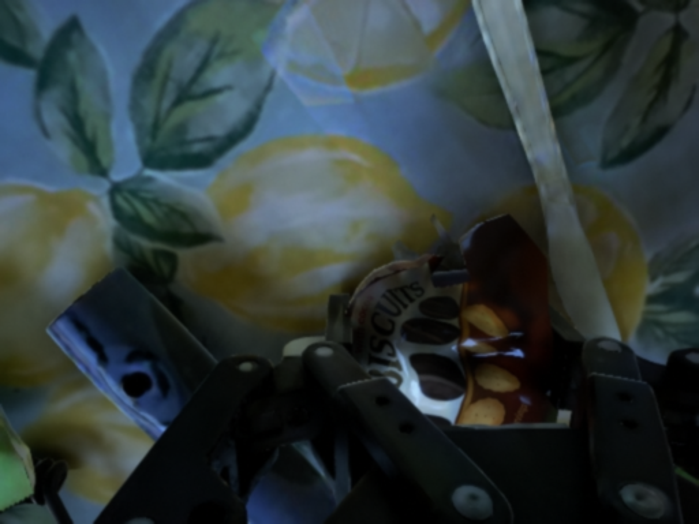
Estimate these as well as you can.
Input: please estimate depth for the surface at x=350, y=431
Output: That's 9.6 centimetres.
Input: Need depth of the white plastic knife at x=527, y=88 from the camera.
Output: 14.3 centimetres or so.
Input: Please tell me the depth of the surface at x=608, y=401 as seen from the camera.
Output: Estimated at 9.3 centimetres.
Input: Can you tell how far the surface at x=522, y=328 is from the camera?
Output: Its depth is about 13.6 centimetres.
Input: Note to self: check how much farther the surface at x=44, y=422 is from the camera than the surface at x=34, y=112.
Output: Approximately 3.7 centimetres.
Input: Distance of the surface at x=43, y=228 from camera < 10 centimetres? True or false?
Output: False.
